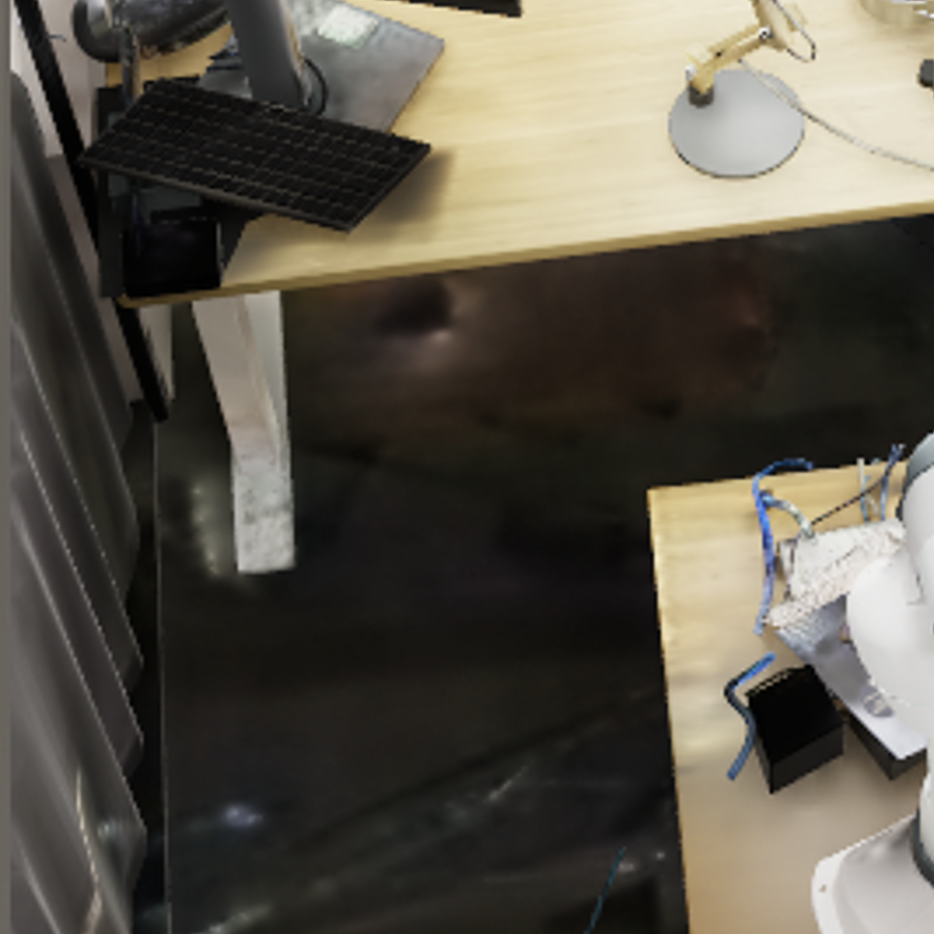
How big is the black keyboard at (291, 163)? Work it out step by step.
True span ≈ 31.8 cm
Endpoints: (115, 119), (391, 188)
Span in the image = sqrt((391 - 115)^2 + (188 - 119)^2) = 284 px
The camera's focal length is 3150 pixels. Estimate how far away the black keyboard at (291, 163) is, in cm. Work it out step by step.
Depth = focal length * true span / span in the image = 3150 * 31.8 / 284 = 352.7 cm
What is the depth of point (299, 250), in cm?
350.6
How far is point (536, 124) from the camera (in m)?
3.54
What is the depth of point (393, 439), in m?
4.28
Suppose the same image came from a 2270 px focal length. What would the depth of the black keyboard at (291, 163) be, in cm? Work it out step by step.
Depth = focal length * true span / span in the image = 2270 * 31.8 / 284 = 254.2 cm
